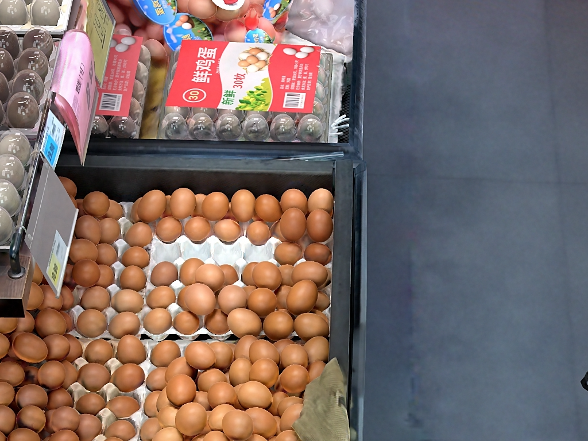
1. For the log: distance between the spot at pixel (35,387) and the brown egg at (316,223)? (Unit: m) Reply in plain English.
Going straight from the spot at pixel (35,387) to the brown egg at (316,223) covers 0.52 m.
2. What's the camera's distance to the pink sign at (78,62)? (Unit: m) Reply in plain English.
The distance between the lens and the pink sign at (78,62) is 2.25 m.
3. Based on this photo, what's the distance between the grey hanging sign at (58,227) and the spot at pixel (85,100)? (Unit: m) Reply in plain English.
The vector from the grey hanging sign at (58,227) to the spot at pixel (85,100) has a length of 0.22 m.
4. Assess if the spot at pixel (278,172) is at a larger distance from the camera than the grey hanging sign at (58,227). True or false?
true
